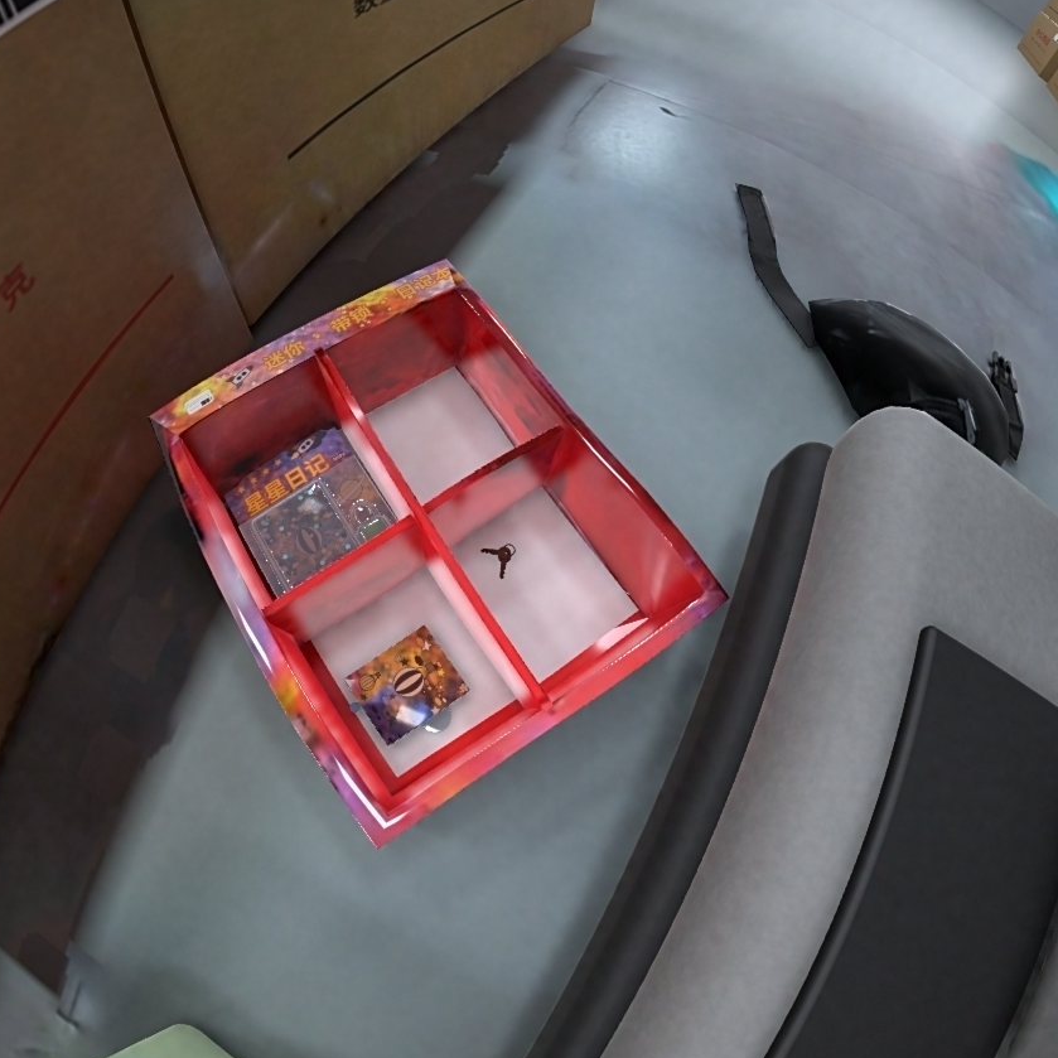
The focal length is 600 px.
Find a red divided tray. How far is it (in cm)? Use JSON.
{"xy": [578, 633], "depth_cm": 40.5}
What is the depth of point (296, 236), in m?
0.442
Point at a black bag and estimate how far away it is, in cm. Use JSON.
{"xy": [961, 399], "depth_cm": 40.6}
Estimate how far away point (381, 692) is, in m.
0.381
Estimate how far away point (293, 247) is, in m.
0.447
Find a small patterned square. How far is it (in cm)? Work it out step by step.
Position in the image: (391, 695)
Endpoints: (370, 720), (452, 665)
Size in the image = sqrt((452 - 370)^2 + (720 - 665)^2) = 99 px
Physical size ≈ 6.5 cm
Distance from the camera = focal length * physical size / size in the image = 600 * 6.5 / 99 = 39.4 cm
